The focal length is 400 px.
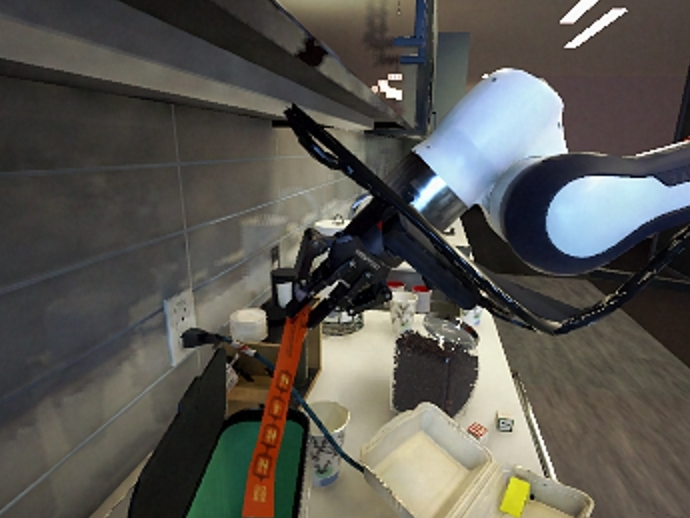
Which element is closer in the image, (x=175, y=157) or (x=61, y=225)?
(x=61, y=225)

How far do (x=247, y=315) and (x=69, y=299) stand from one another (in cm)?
33.2

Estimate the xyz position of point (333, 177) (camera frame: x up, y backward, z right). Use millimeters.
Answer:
(321, -1574, -42)

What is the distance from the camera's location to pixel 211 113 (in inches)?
28.22

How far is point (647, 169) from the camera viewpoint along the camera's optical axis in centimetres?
29.1

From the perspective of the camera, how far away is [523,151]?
0.38m

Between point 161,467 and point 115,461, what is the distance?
0.949 ft

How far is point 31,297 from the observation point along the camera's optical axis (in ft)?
1.39

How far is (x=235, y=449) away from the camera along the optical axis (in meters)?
0.54

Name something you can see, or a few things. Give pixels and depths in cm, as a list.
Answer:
- takeout container [469,495]: 59.2 cm
- black power plug [201,339]: 65.7 cm
- small white container [245,323]: 73.9 cm
- coffee jar [427,373]: 77.3 cm

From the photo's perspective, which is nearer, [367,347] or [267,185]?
[267,185]

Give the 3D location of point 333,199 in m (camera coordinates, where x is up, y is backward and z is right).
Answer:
(0.239, -1.595, -0.042)

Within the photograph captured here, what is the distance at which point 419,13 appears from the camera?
1.319 feet

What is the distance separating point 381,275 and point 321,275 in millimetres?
69

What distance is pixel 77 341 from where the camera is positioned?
1.574 ft

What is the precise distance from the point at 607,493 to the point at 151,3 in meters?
2.22

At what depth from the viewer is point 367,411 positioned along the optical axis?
0.87 m
